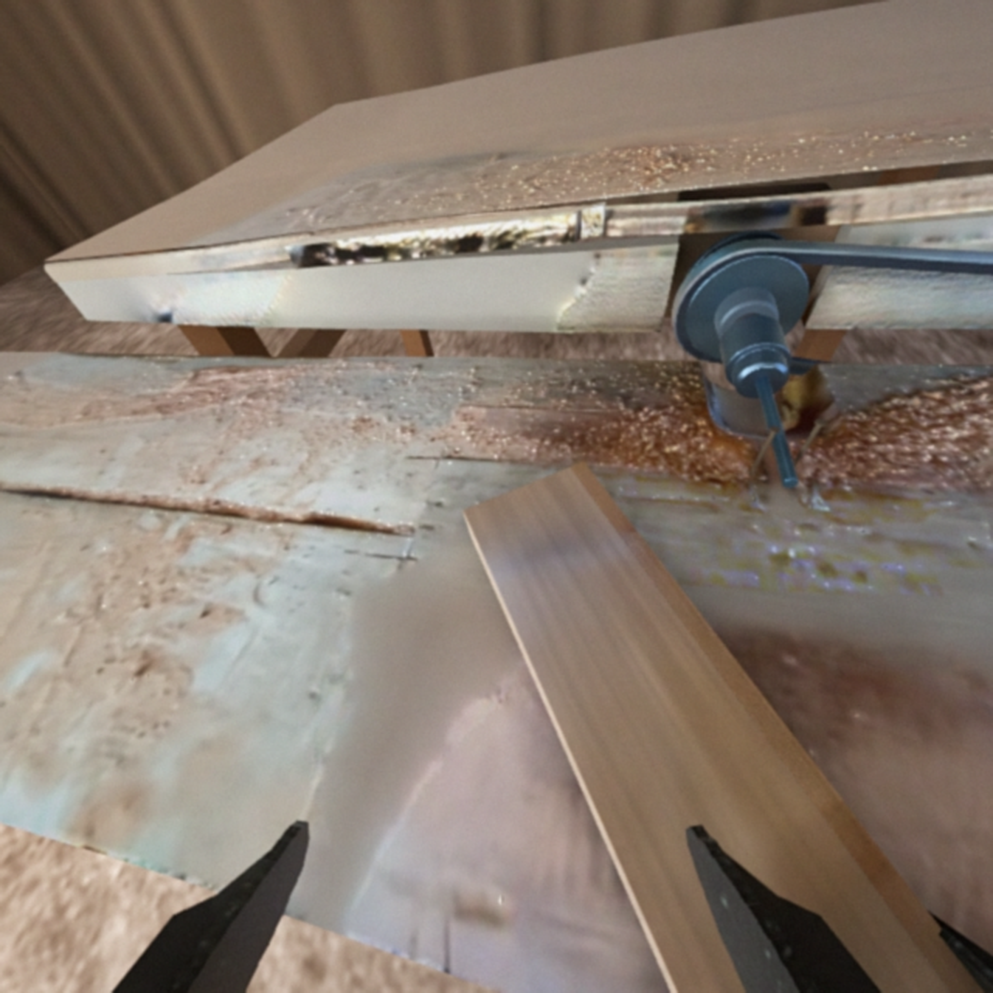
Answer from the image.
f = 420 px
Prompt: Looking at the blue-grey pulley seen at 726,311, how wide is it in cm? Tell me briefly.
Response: To grasp the blue-grey pulley seen at 726,311, the gripper must open about 8.8 cm.

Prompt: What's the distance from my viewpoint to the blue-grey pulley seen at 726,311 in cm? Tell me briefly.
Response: The blue-grey pulley seen at 726,311 is at a depth of 34.0 cm.

